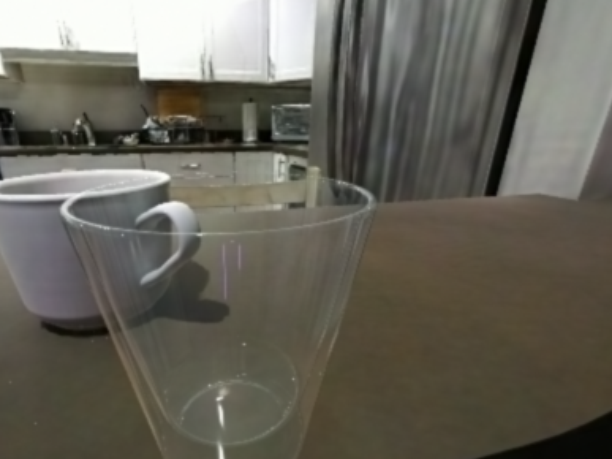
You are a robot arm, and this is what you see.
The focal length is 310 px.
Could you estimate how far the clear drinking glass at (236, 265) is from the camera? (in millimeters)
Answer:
approx. 48 millimeters
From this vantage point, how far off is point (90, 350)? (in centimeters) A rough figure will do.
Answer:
approx. 13 centimeters
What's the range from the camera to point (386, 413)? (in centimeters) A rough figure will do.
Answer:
approx. 12 centimeters
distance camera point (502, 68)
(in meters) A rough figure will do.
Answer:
approx. 0.60 meters
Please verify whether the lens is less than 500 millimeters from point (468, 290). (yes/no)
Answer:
yes
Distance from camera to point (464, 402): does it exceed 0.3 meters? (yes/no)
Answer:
no
